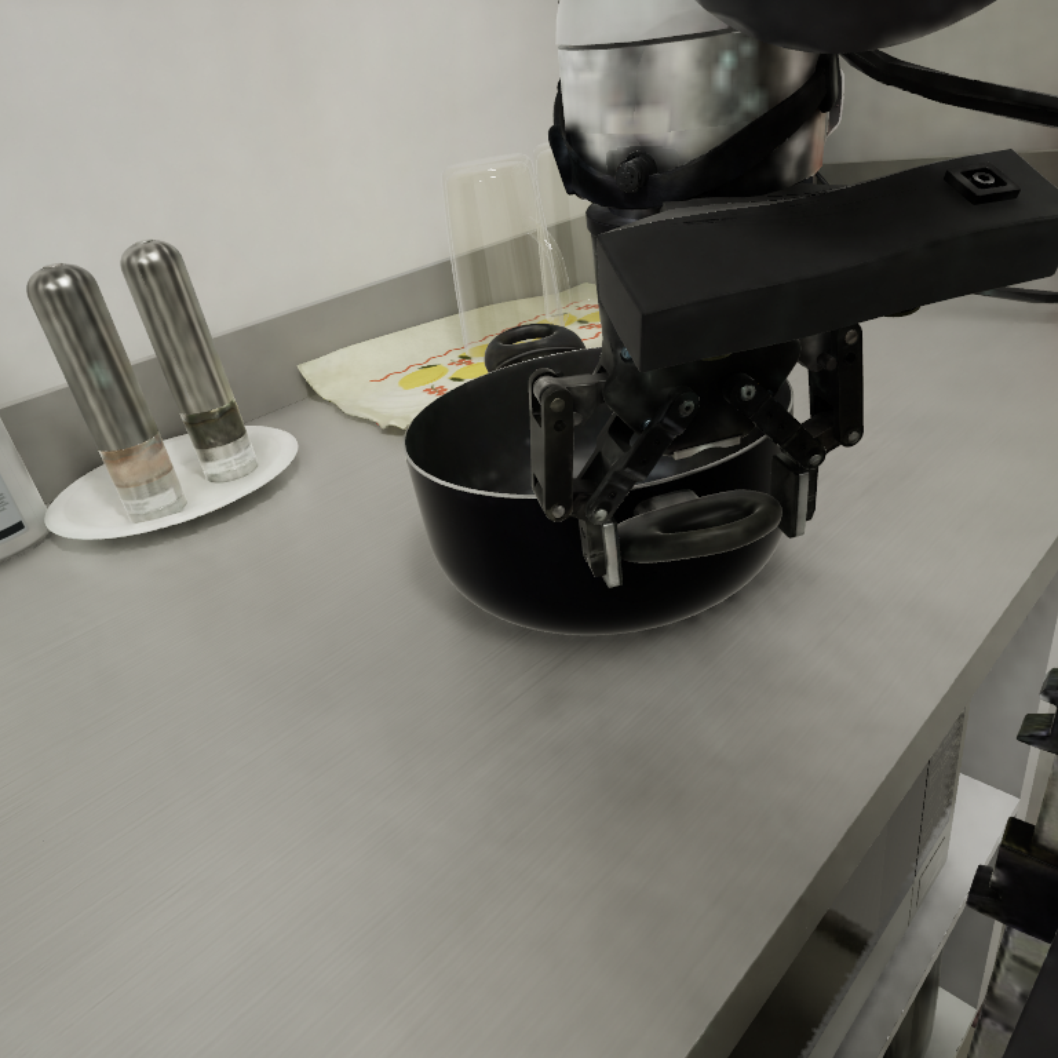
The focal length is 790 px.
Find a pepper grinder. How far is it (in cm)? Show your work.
Pixel: (227, 436)
Edges: (195, 451), (246, 432)
Size in pixels = sqrt((246 - 195)^2 + (451 - 432)^2) = 54 px
Physical size: about 4.9 cm
Distance = focal length * physical size / size in pixels = 790 * 4.9 / 54 = 71.7 cm
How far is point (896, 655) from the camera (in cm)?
41.7
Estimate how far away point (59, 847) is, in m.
0.389
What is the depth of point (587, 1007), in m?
0.284
